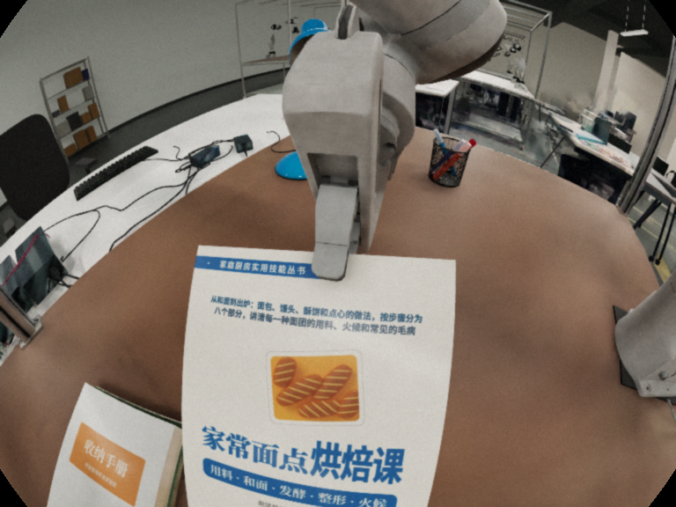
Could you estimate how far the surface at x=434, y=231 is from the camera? 19.0 inches
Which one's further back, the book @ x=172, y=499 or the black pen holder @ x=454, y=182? the black pen holder
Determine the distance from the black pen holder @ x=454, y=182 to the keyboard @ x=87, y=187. 44.7 inches
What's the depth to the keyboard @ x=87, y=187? 25.8 inches
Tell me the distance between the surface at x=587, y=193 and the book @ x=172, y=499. 48.0 inches
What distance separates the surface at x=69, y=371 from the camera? 9.9 inches
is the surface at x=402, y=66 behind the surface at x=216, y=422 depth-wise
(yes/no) yes
